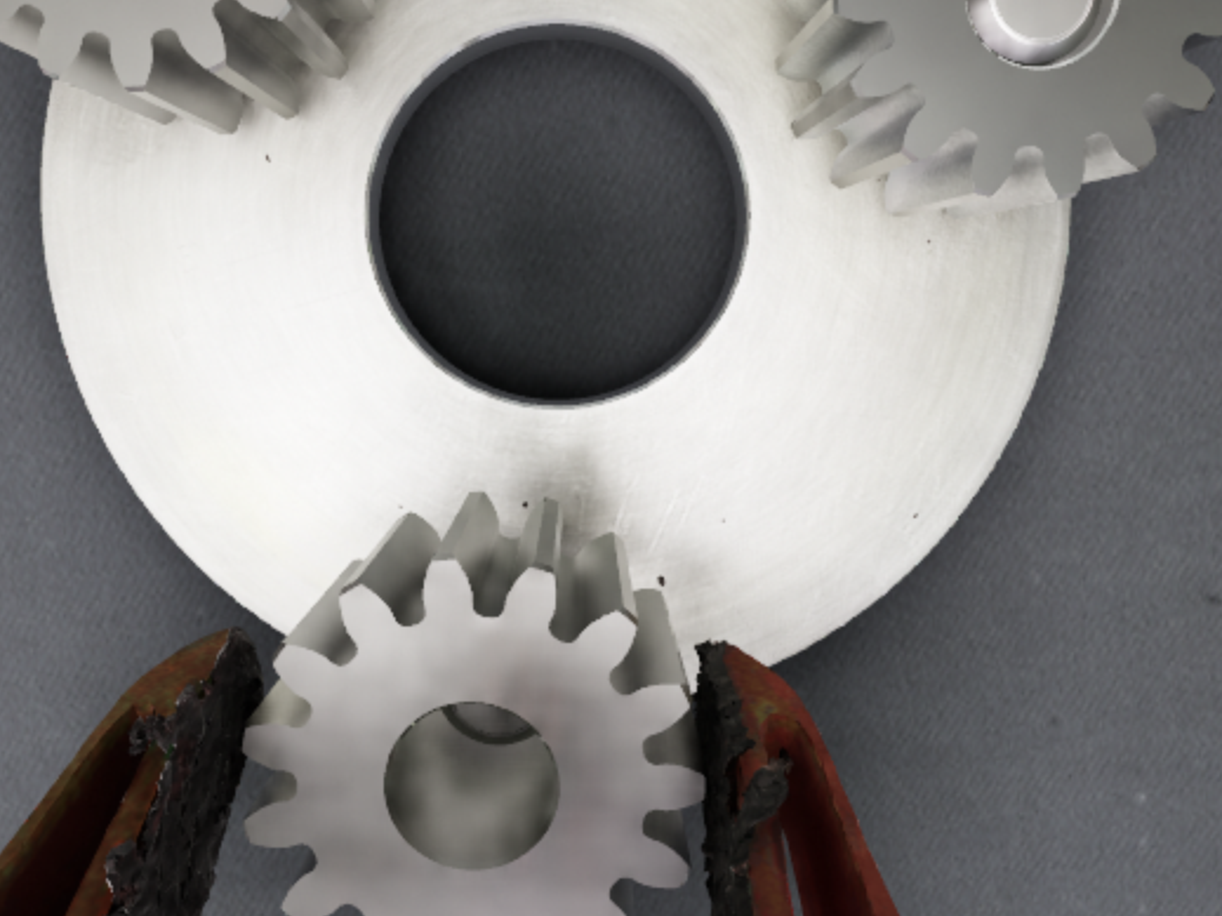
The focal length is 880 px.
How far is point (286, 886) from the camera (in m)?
0.134
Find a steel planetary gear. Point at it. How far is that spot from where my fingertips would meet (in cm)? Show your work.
Where the fingertips would meet: pixel (487, 682), depth ≈ 9.2 cm
Steel planetary gear: pixel (556, 846), depth ≈ 7.9 cm
Ahead = object depth - fingertip depth = 7.9 - 9.2 = -1.3 cm
Right of the fingertips ≈ 0.7 cm
Down from the fingertips ≈ 1.0 cm
Distance = sqrt(ahead^2 + right^2 + down^2) = sqrt((-1.3)^2 + 0.7^2 + 1.0^2) = 1.8 cm
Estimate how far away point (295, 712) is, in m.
0.081
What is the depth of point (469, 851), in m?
0.081
